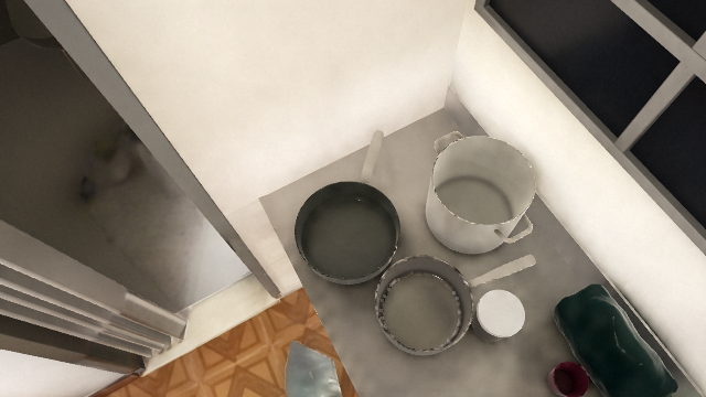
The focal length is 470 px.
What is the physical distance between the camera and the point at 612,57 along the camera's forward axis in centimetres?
72.3

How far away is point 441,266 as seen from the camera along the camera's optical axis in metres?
1.067

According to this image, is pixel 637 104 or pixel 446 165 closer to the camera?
pixel 637 104

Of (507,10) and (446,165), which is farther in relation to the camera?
(446,165)

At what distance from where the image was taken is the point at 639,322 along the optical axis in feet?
3.191

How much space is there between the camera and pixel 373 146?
1.194 metres

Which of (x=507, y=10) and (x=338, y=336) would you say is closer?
(x=507, y=10)

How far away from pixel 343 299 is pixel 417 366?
0.731 feet

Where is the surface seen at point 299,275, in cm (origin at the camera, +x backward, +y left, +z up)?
(-114.0, 12.9, -18.4)

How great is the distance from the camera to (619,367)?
0.917m

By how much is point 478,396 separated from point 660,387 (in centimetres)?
34.2

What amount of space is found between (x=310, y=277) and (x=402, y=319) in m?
0.238

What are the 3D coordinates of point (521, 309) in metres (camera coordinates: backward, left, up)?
(-0.974, -0.346, -0.228)

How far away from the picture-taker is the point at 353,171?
4.139ft

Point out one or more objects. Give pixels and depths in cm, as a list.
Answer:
- off-white stockpot [480, 170]: 119.2 cm
- grey saucepan [426, 301]: 109.8 cm
- dark red cup [576, 386]: 99.1 cm
- dark green pan [344, 249]: 116.4 cm

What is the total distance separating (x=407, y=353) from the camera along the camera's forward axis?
1.053 m

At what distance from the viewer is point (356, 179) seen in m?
1.251

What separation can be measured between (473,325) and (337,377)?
883mm
